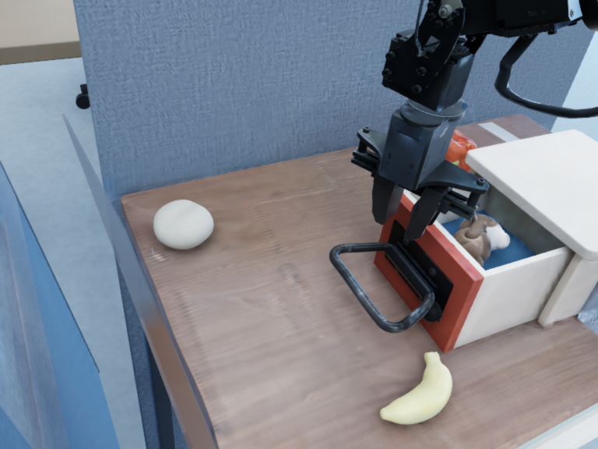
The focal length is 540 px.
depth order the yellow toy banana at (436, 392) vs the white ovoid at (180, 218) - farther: The white ovoid.
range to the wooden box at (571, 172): 0.50 m.
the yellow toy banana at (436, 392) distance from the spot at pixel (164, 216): 0.28 m.
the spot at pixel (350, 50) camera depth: 0.60 m.
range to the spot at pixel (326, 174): 0.64 m.
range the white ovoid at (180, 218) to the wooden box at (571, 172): 0.36 m.
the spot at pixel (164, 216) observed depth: 0.51 m.
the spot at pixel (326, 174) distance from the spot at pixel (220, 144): 0.13 m.
